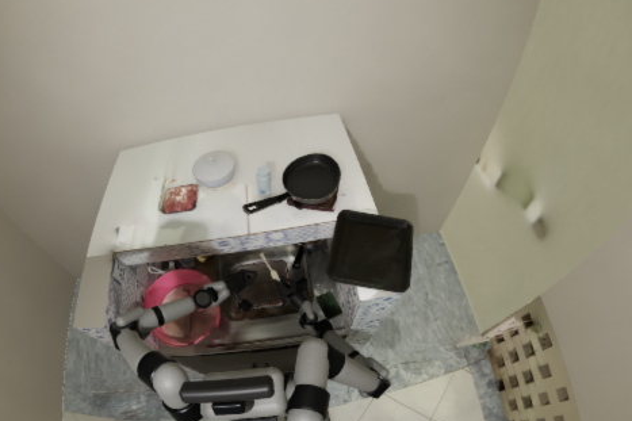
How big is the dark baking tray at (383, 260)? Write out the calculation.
Actual span ≈ 24.6 cm
Opposite edges: (331, 244), (412, 258)
Apparent span = sqrt((412 - 331)^2 + (258 - 244)^2) = 82 px
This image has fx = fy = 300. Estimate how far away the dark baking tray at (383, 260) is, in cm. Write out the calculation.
Depth = focal length * actual span / apparent span = 300 * 24.6 / 82 = 90.0 cm
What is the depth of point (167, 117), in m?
1.16
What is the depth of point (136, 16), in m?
0.78
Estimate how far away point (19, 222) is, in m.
1.42
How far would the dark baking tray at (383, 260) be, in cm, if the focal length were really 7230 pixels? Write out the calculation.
Depth = focal length * actual span / apparent span = 7230 * 24.6 / 82 = 2169.0 cm
